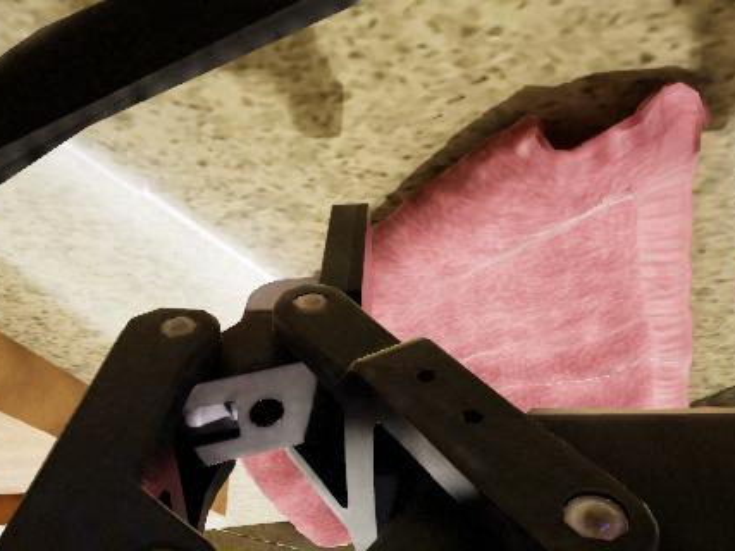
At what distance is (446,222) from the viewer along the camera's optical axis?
184 millimetres

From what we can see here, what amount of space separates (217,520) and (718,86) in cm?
49.4

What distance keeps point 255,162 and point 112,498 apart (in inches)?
4.50

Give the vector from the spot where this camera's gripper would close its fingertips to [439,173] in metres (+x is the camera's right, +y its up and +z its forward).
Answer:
(-0.021, 0.014, 0.020)

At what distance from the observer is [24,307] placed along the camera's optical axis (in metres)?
0.262

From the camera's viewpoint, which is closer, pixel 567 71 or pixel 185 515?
pixel 185 515

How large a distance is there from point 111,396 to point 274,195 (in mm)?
106

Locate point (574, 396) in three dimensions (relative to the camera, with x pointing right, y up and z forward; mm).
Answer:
(76, -45, 303)

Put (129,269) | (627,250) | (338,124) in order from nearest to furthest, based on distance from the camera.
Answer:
1. (338,124)
2. (627,250)
3. (129,269)

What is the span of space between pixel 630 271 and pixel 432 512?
160 millimetres

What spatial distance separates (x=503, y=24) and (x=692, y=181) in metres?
0.069

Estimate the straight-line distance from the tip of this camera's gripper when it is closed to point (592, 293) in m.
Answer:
0.067

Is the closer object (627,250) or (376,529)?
(376,529)

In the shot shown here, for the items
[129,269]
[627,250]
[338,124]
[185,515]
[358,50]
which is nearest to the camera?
[185,515]

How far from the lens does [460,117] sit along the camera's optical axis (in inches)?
6.86

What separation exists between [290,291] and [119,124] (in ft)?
0.252

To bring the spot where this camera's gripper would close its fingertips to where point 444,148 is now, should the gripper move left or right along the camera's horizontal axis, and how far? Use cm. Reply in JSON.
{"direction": "left", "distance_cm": 2.0}

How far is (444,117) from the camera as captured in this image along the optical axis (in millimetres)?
174

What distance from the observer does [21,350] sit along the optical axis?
0.950 feet

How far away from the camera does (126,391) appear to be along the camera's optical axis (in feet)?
0.337

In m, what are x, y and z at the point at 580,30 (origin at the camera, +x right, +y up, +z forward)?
(0.039, 0.045, 0.151)

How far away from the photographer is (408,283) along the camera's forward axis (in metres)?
0.209

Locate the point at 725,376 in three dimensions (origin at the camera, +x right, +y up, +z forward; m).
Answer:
(0.137, -0.038, 0.313)

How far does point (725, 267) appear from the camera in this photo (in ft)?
0.766

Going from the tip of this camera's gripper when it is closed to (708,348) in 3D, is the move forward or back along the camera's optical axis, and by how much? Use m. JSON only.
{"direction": "forward", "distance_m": 0.116}

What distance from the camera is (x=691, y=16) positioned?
147 millimetres

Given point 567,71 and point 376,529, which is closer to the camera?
point 376,529
